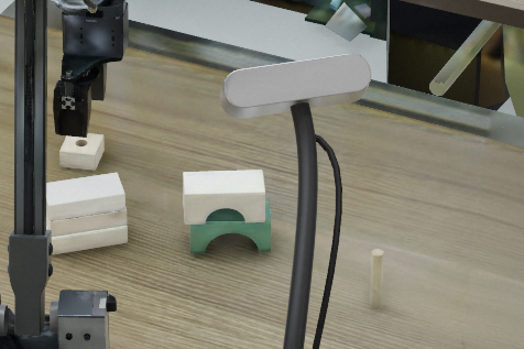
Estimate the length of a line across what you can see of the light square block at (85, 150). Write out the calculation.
Real size ≈ 3.6 cm
Endpoints: (60, 148), (103, 152)
Apparent size = √((103 − 60)² + (152 − 148)²) = 43 px
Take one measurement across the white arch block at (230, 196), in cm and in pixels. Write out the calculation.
Real size ≈ 6.2 cm
Endpoints: (182, 198), (265, 195)
Apparent size = √((265 − 182)² + (198 − 195)²) = 83 px
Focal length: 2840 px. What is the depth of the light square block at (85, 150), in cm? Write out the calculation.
Distance = focal length × real size ÷ apparent size = 2840 × 3.6 ÷ 43 = 237.8 cm
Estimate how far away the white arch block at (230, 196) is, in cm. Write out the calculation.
Distance = focal length × real size ÷ apparent size = 2840 × 6.2 ÷ 83 = 212.1 cm
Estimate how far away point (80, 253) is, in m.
2.157
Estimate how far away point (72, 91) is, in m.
2.163
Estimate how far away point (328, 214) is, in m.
2.196
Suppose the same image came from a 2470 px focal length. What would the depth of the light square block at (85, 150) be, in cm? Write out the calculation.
Distance = focal length × real size ÷ apparent size = 2470 × 3.6 ÷ 43 = 206.8 cm
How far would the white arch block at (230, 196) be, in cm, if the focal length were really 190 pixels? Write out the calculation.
Distance = focal length × real size ÷ apparent size = 190 × 6.2 ÷ 83 = 14.2 cm
